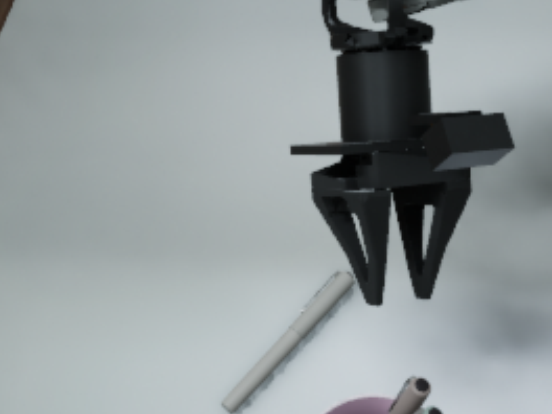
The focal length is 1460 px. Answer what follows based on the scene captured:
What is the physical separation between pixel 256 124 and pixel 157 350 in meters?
0.223

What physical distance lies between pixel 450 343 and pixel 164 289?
23.4cm

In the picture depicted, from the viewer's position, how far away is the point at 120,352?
1119 mm

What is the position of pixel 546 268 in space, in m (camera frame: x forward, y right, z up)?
(1.079, 0.201, -0.046)

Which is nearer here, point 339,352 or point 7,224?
point 339,352

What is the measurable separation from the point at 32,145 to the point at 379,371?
393mm

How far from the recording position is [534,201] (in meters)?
1.117

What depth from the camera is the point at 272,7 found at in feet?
4.280

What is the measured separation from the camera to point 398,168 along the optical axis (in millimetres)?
867

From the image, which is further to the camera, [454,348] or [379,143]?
[454,348]

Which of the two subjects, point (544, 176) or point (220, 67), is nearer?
point (544, 176)

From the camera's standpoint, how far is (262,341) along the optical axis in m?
1.097

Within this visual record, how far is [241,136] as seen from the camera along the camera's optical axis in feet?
4.008

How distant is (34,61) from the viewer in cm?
132.9

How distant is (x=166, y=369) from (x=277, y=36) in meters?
0.336

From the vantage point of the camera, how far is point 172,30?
4.313 feet

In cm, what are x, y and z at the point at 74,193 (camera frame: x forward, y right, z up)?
(122.5, -16.8, 1.1)
